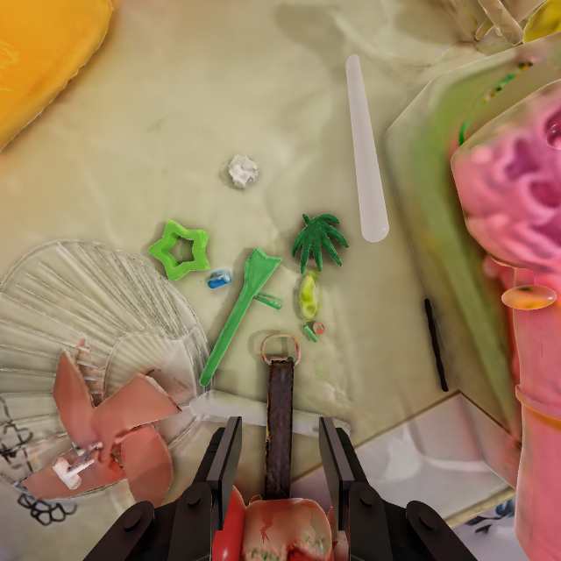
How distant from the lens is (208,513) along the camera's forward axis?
66mm

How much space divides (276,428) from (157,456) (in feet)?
0.341

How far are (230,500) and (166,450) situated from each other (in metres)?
0.067

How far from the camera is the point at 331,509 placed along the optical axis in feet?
0.476

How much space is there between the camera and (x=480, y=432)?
0.154 m

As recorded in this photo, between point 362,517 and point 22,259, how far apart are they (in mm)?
279

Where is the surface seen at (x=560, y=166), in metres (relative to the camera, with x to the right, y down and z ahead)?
(0.122, -0.050, 0.081)

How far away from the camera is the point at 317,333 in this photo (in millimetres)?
153

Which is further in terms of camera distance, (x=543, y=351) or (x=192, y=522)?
(x=543, y=351)

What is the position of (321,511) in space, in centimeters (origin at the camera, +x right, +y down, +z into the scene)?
(3.0, 16.8, 13.5)

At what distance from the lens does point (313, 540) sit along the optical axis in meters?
0.120

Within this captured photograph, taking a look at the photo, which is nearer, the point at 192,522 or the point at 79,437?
the point at 192,522

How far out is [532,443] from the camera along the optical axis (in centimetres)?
10.9

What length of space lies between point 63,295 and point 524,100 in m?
0.325

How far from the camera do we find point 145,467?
15.5cm

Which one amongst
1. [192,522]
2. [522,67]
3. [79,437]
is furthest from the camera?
[79,437]

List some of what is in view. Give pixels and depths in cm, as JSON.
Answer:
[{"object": "white translucent stick", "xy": [358, 112], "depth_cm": 13.9}, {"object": "dark brown strap", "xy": [280, 377], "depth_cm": 15.1}, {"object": "green stick", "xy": [258, 278], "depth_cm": 14.7}, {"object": "green star ring", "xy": [199, 258], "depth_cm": 14.6}, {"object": "thin black stick", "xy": [429, 316], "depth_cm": 15.3}, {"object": "salmon-pink pinwheel", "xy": [78, 469], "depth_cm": 13.6}]

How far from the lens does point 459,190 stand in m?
0.109
